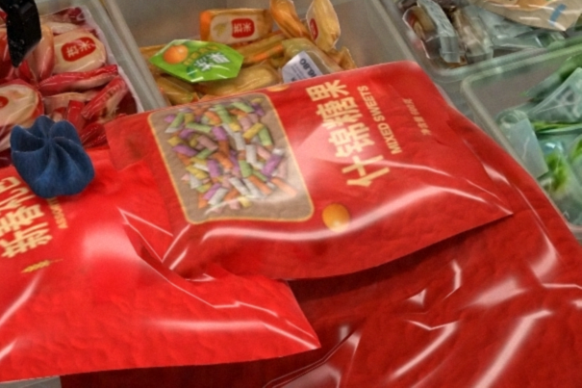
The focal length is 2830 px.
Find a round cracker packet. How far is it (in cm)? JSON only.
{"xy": [13, 103], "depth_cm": 313.7}
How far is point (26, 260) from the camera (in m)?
2.82
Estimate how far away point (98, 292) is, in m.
2.78
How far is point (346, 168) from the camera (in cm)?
296.7
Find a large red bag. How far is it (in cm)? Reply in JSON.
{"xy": [382, 153], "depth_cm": 298.5}
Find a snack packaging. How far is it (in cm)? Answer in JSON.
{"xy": [506, 39], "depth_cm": 320.0}
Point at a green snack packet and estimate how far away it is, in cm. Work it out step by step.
Location: (225, 64)
Endpoints: (153, 56), (240, 67)
Size in pixels = √((240 − 153)² + (67 − 56)²) = 88 px
Physical size ≈ 10.7 cm
Distance from the camera = focal length × physical size / size in pixels = 2830 × 10.7 / 88 = 344.1 cm
